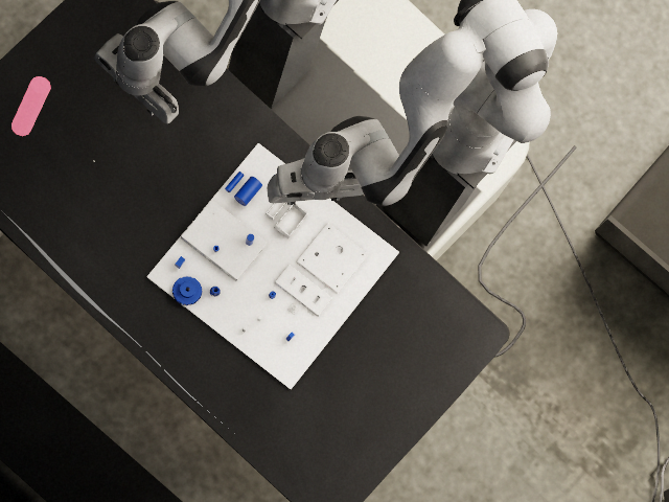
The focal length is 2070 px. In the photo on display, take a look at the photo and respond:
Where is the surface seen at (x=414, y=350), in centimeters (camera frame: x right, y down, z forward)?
(16.9, 21.1, 439.0)

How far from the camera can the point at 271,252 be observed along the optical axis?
14.429ft

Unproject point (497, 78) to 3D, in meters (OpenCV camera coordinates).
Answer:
(0.304, -0.321, 3.873)

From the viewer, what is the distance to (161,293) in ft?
14.271

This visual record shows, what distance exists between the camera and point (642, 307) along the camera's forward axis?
531.0 centimetres

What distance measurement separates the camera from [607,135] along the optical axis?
5.423 metres

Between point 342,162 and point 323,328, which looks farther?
point 323,328

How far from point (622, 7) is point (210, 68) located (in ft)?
6.089

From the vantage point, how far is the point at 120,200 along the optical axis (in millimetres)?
4391

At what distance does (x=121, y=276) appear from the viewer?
4348 mm

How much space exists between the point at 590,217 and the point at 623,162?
178 millimetres

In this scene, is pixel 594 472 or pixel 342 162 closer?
pixel 342 162

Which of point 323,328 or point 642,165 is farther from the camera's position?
point 642,165

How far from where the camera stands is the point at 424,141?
3.954m

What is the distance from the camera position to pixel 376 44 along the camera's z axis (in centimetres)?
508.9

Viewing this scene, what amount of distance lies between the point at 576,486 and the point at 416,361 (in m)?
0.958

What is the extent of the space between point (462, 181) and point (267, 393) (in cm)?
64.0

